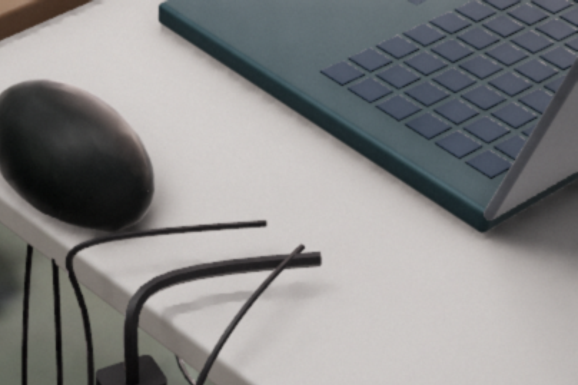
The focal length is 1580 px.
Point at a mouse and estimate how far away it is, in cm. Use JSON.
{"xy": [67, 153], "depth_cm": 64.2}
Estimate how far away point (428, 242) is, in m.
0.650
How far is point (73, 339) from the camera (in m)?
1.572
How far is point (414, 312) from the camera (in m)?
0.615
